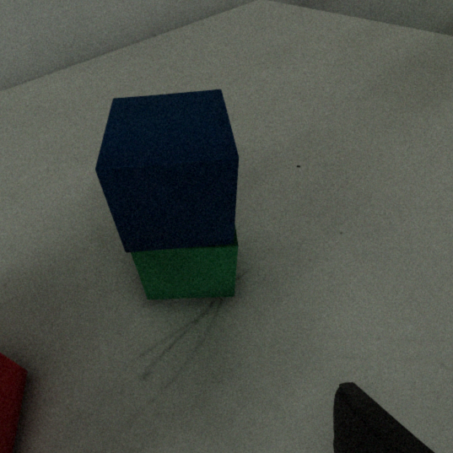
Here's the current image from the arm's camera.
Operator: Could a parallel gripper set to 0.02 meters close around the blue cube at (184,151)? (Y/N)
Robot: N
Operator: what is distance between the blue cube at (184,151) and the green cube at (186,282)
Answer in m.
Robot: about 0.08 meters
